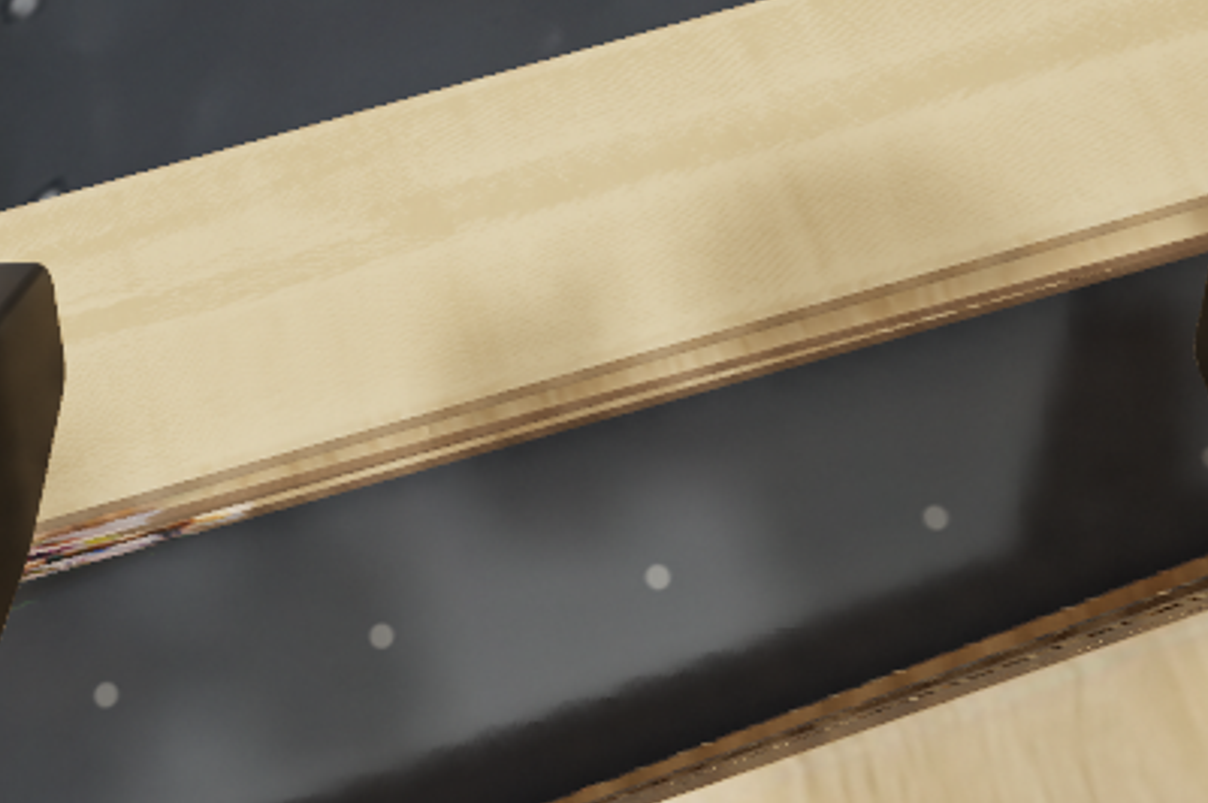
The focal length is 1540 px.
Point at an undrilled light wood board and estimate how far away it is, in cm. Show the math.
Position in the image: (1200, 52)
Opposite edges: (621, 39), (707, 346)
Span in pixels = √((707 - 621)² + (346 - 39)²) = 319 px
Physical span ≈ 9.1 cm
Distance = focal length · physical span / span in pixels = 1540 · 9.1 / 319 = 43.9 cm
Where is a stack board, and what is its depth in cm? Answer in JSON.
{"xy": [1127, 252], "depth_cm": 42.2}
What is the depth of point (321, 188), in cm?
43.1
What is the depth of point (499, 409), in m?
0.422
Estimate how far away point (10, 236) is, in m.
0.434
